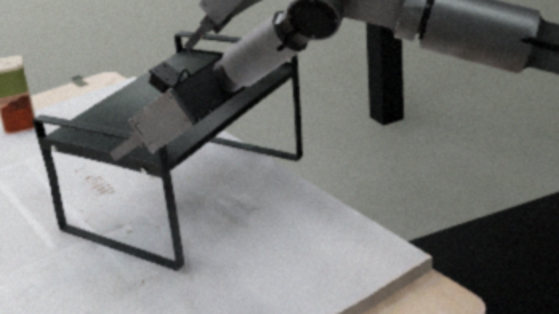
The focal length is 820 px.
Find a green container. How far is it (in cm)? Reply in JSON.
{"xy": [12, 106], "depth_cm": 144.7}
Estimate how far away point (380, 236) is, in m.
1.045
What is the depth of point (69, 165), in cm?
133.3
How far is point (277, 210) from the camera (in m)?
1.130
